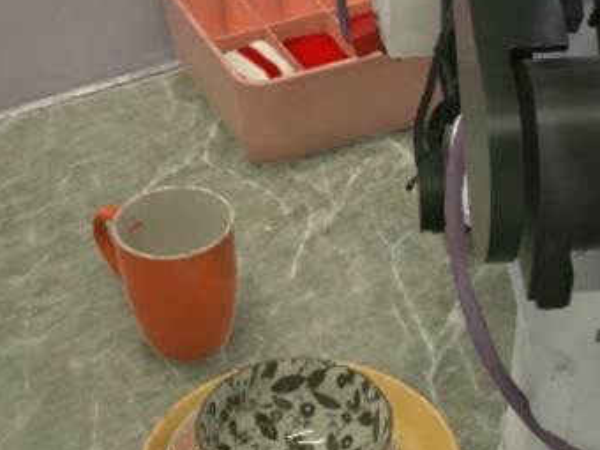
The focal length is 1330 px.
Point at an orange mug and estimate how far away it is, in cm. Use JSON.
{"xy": [168, 233], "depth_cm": 94.0}
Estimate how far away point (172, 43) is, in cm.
127.1
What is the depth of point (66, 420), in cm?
90.2
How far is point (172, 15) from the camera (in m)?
1.195
